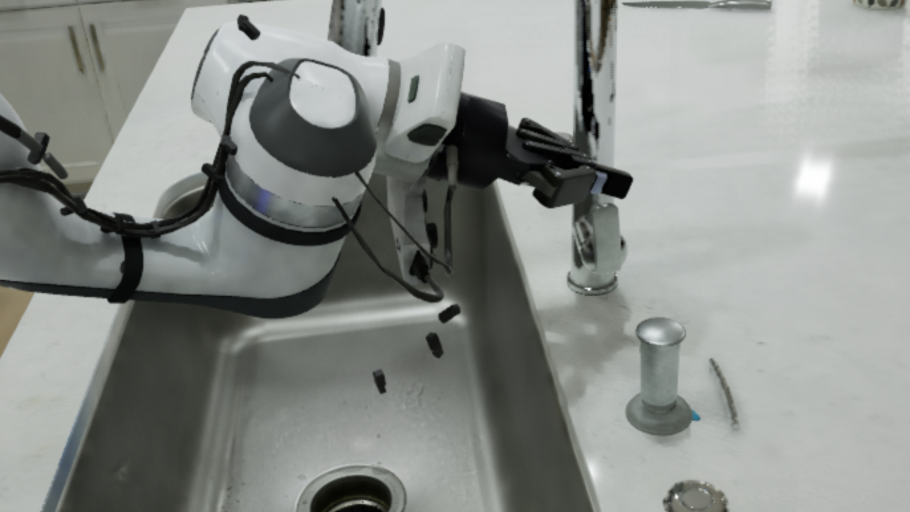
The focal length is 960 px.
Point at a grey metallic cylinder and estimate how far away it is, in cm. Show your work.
Pixel: (659, 386)
Edges: (660, 317), (660, 405)
Apparent size = 405 − 317 = 88 px
Actual size ≈ 7.0 cm
Distance from the camera = focal length × actual size ÷ apparent size = 960 × 7.0 ÷ 88 = 76.4 cm
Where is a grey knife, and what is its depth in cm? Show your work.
Pixel: (740, 3)
Edges: (623, 3), (772, 3)
Apparent size = 772 − 623 = 149 px
Actual size ≈ 26.1 cm
Distance from the camera = focal length × actual size ÷ apparent size = 960 × 26.1 ÷ 149 = 168.2 cm
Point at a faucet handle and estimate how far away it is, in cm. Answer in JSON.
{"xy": [610, 256], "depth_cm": 85.5}
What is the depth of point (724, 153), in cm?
119.7
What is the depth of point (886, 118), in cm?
126.2
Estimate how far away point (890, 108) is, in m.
1.292
